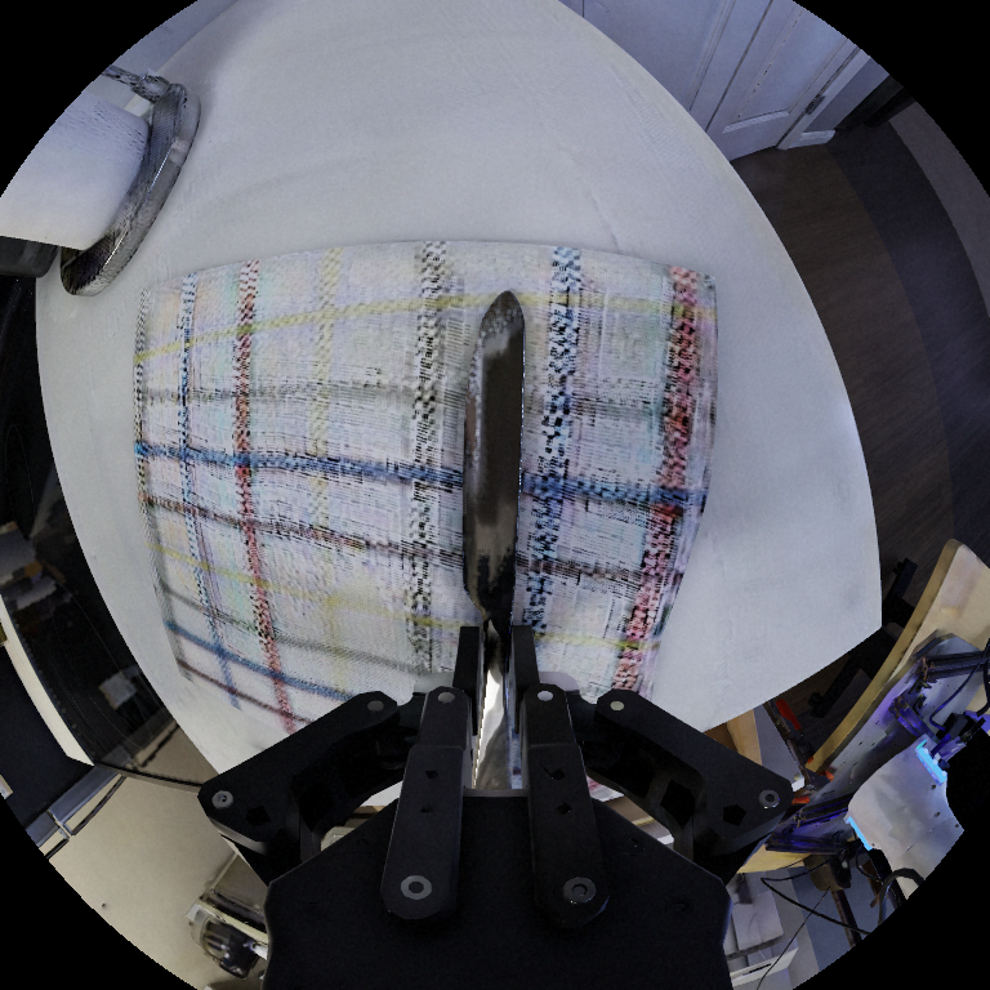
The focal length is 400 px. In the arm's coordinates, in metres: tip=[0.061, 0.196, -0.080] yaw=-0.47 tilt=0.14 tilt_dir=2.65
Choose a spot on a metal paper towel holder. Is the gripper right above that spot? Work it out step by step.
Metal paper towel holder: at (128, 233)
Where the gripper would land: (498, 638)
Gap right in the picture: about -0.219 m
Gap up in the picture: about 0.211 m
Picture right, in the arm's axes = (cos(yaw), sin(yaw)) = (cos(-0.47), sin(-0.47)) = (0.892, -0.453)
Picture up, in the arm's axes = (-sin(yaw), cos(yaw)) = (0.453, 0.892)
Move = gap right * picture right + gap up * picture up = -0.219 * (0.892, -0.453) + 0.211 * (0.453, 0.892) = (-0.100, 0.287) m
New position = tip + move = (0.061, 0.196) + (-0.100, 0.287) = (-0.039, 0.483) m
Distance to move = sqrt((-0.100)^2 + 0.287^2) = 0.304 m
Lined up (within 0.02 m)? 0.304 >= 0.02, so no
